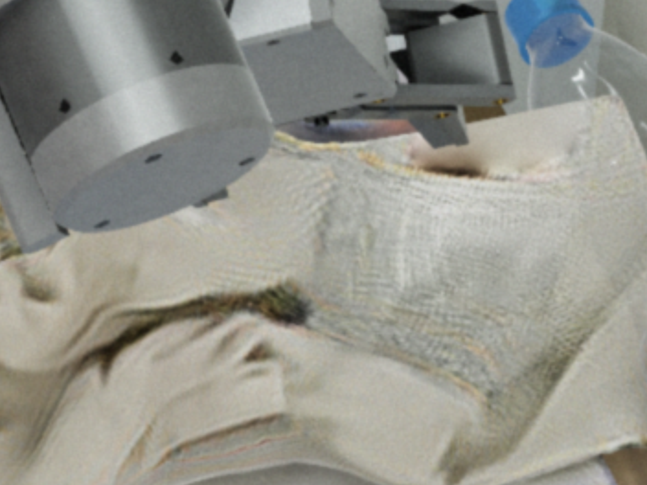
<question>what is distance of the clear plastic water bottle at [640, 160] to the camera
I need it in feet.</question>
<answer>5.0 ft</answer>
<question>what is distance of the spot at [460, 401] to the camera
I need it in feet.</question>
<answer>4.8 ft</answer>
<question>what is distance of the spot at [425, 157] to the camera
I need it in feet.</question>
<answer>5.1 ft</answer>
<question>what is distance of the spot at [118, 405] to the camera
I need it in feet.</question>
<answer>4.7 ft</answer>
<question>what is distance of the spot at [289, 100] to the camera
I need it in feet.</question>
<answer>3.9 ft</answer>
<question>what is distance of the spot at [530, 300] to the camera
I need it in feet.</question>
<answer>5.0 ft</answer>
